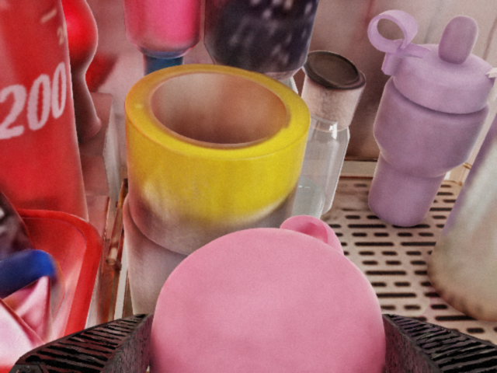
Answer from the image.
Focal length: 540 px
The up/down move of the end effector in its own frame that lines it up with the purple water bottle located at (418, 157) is 1.6 centimeters up.
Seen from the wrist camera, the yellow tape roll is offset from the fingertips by 2.7 centimeters to the left.
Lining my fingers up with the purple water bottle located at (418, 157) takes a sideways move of 14.0 centimeters to the right.
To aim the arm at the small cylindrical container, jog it 6.0 centimeters to the right and 6.9 centimeters up.
